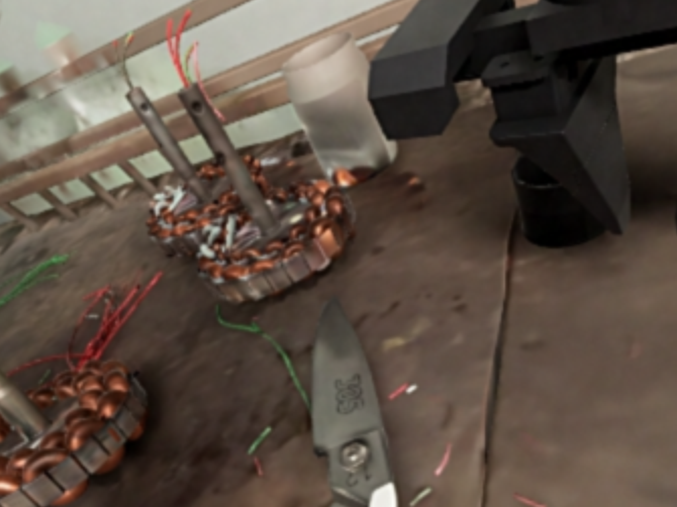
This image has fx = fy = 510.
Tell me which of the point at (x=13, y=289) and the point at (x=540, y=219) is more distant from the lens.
The point at (x=13, y=289).
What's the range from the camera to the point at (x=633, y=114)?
0.421 meters.
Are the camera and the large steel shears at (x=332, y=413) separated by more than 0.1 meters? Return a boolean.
True
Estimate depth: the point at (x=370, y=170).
0.519 meters.
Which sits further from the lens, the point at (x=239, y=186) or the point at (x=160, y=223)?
The point at (x=160, y=223).
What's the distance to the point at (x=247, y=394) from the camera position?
0.347 meters.
